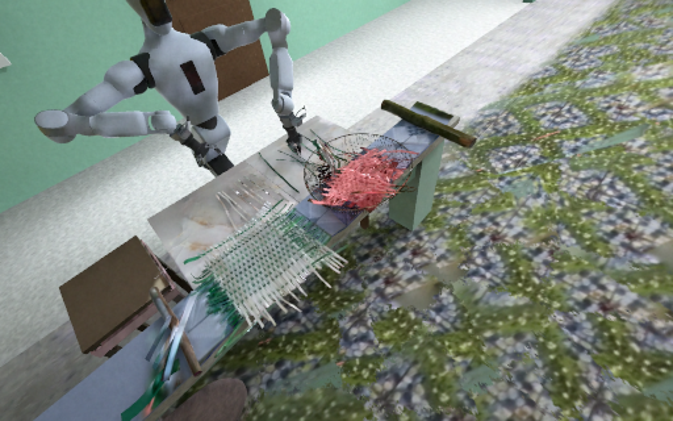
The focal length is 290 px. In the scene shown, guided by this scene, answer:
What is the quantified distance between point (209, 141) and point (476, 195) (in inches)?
70.79

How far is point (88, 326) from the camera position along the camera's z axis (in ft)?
3.808

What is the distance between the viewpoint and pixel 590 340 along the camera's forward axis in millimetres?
1427

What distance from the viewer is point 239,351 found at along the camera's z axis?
162.5 centimetres

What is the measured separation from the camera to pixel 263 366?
1.559m

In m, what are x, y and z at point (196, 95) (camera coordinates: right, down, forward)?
(-0.667, -0.548, 1.386)

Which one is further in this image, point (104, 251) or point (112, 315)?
point (104, 251)

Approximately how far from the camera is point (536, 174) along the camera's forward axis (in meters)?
2.146

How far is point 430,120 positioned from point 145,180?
8.728 feet

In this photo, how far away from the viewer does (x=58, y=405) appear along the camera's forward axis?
2.847ft

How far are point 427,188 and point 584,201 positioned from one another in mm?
1101

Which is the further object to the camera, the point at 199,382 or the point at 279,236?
the point at 199,382

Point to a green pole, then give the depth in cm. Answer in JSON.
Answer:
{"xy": [433, 125], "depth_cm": 140.6}

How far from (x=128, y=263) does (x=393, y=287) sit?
1.377 m

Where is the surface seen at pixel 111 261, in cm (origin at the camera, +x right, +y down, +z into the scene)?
(-105.3, 23.6, 135.9)

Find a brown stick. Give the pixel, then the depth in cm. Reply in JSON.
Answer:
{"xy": [163, 304], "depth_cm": 100.7}

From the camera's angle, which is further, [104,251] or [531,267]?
[104,251]

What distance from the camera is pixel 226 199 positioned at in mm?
1489

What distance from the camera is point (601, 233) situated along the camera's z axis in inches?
70.03
